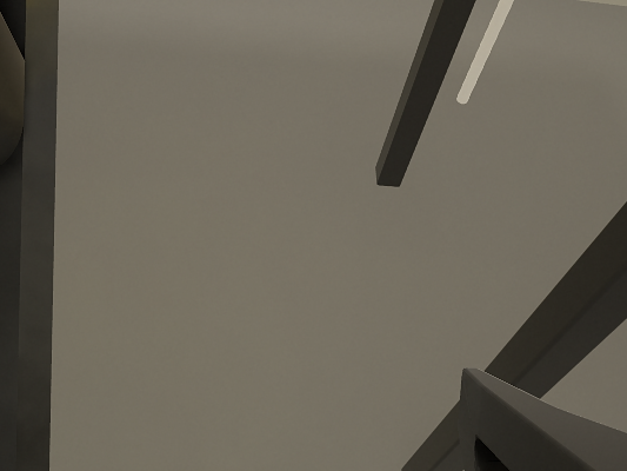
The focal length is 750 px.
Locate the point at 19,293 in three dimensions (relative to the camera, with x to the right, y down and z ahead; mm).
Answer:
(-10, 2, 26)

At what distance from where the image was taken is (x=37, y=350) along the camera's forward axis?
0.089 feet

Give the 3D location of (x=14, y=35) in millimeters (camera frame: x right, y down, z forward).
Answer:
(-10, -7, 26)

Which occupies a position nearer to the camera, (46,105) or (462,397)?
(46,105)

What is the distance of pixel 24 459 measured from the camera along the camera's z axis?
0.03 metres

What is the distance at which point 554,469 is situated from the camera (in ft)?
0.30

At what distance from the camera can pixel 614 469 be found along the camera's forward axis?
0.266 ft

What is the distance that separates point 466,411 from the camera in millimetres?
139

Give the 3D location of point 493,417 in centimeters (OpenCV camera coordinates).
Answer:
(2.9, 2.9, 11.8)

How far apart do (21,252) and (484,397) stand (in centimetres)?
10.8

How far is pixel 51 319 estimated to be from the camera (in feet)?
0.09

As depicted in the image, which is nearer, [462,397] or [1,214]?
[1,214]

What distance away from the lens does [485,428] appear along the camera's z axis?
0.405ft

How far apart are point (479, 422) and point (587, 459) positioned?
0.04 metres

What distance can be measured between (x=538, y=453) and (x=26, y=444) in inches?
3.33

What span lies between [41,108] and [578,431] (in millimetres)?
87

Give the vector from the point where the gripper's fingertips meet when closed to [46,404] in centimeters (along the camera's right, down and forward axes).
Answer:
(1.1, -2.5, -11.8)

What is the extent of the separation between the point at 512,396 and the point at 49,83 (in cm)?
10.2

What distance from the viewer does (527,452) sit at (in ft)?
0.34

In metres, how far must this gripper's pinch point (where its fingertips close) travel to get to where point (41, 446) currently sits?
0.12

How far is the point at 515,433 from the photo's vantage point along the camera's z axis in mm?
107

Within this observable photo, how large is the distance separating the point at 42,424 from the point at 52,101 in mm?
12
